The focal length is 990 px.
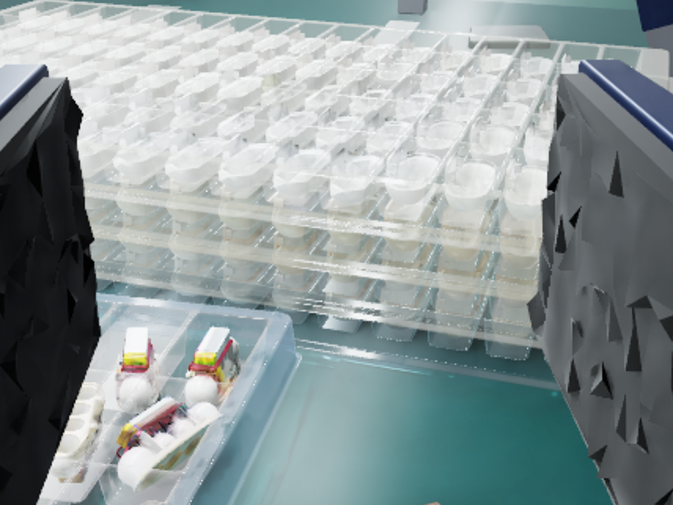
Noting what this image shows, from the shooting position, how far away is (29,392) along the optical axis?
69mm

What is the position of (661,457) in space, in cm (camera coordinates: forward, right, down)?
(6.1, 2.0, 1.3)

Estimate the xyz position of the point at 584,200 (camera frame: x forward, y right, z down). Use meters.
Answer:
(0.078, 0.019, -0.004)

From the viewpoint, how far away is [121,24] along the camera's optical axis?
863 millimetres

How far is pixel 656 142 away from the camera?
67 millimetres

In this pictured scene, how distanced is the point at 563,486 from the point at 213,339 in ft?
0.59

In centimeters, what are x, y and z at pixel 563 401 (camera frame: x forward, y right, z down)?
(48.4, 11.2, 7.4)

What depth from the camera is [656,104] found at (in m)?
0.07

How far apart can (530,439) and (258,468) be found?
0.13 m

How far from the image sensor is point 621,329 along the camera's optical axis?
0.07 meters

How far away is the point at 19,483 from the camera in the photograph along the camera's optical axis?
0.07m

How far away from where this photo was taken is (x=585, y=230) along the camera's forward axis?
76mm

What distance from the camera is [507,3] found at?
4.969 feet

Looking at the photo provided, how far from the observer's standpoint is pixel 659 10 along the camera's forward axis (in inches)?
21.09

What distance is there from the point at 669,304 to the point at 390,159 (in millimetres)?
461

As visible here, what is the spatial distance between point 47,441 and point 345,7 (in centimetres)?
143.6

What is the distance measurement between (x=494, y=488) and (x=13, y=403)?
375 millimetres
